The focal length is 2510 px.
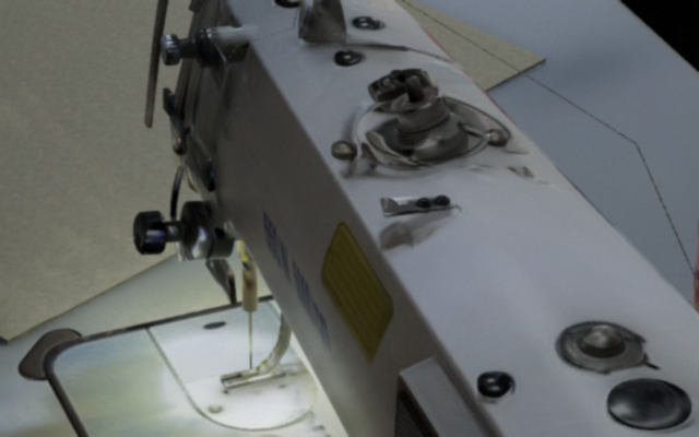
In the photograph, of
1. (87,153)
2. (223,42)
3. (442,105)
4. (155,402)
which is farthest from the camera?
(87,153)

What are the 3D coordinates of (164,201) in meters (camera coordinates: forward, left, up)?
(1.295, 0.095, 0.009)

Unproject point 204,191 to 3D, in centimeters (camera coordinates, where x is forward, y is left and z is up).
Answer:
(107.4, 6.2, 1.1)

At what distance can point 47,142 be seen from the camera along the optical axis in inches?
52.90

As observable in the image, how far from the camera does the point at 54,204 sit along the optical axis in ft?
4.238

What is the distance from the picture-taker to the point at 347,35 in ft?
3.253

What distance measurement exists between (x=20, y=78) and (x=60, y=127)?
0.059 metres

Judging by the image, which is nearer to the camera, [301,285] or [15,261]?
[301,285]

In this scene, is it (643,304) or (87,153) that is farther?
(87,153)

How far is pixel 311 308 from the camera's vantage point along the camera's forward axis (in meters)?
0.936

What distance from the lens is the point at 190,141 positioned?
1.059 meters

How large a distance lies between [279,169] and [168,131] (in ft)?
1.306

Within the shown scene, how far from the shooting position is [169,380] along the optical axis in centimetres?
116.9

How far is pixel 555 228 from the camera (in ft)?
2.870

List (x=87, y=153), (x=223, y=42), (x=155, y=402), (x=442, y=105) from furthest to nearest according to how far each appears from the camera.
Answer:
(x=87, y=153), (x=155, y=402), (x=223, y=42), (x=442, y=105)

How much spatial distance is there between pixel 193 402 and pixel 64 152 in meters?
0.231

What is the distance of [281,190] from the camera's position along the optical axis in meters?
0.961

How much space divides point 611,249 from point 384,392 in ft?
0.303

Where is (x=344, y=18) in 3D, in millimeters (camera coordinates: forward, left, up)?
(1004, 2, 80)

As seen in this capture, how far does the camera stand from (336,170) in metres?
0.922

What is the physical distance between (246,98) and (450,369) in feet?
0.712

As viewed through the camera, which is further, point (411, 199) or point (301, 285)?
point (301, 285)

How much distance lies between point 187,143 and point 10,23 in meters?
0.421
